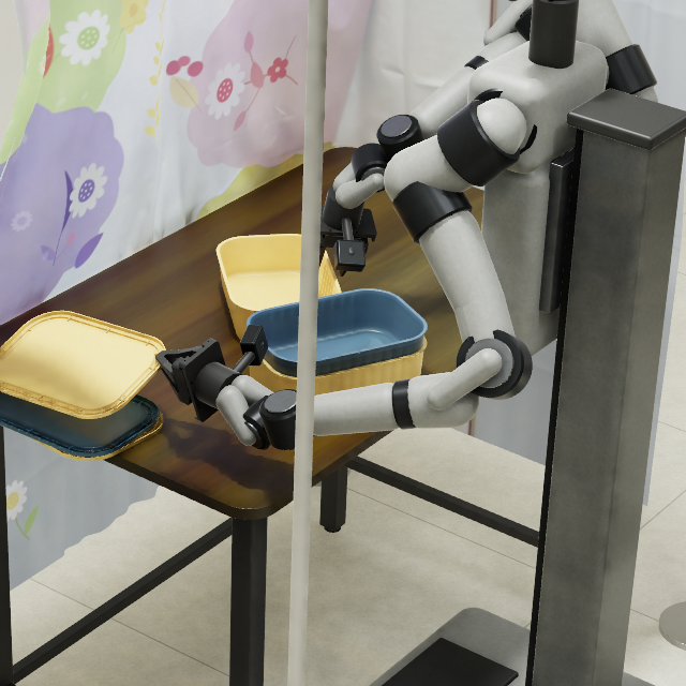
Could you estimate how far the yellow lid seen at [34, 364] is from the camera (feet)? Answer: about 11.0 feet
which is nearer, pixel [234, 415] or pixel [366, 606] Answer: pixel [234, 415]
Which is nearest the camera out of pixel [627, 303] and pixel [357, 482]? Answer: pixel [627, 303]
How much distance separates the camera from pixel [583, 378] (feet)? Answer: about 10.7 feet
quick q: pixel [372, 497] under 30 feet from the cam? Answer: yes
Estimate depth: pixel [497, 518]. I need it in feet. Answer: about 13.8 feet
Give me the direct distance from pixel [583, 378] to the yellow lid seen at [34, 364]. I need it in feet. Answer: about 2.5 feet
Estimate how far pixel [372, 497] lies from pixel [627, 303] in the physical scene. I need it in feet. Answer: about 4.8 feet
